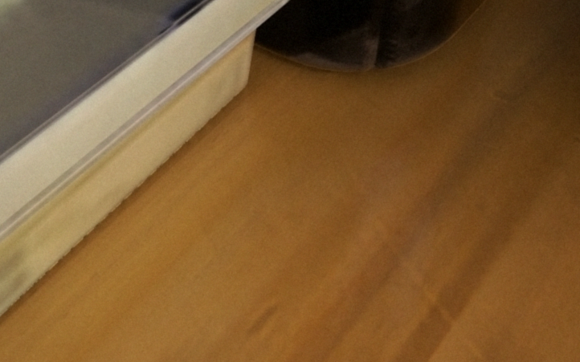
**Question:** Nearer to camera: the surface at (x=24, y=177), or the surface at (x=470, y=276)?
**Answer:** Looks like the surface at (x=24, y=177).

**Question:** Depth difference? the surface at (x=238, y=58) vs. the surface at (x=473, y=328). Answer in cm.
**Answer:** by 4.7 cm

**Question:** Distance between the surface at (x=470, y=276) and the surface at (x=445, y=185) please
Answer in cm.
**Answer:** Around 3.5 cm, point to point.

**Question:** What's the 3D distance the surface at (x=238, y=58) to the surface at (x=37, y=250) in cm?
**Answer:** They're about 9.4 cm apart.

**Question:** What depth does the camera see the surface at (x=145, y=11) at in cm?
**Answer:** It's about 21.9 cm away.

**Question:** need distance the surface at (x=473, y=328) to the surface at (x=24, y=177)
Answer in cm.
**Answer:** About 12.4 cm apart.

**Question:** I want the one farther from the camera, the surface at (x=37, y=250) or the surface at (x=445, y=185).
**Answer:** The surface at (x=445, y=185) is the farther one.

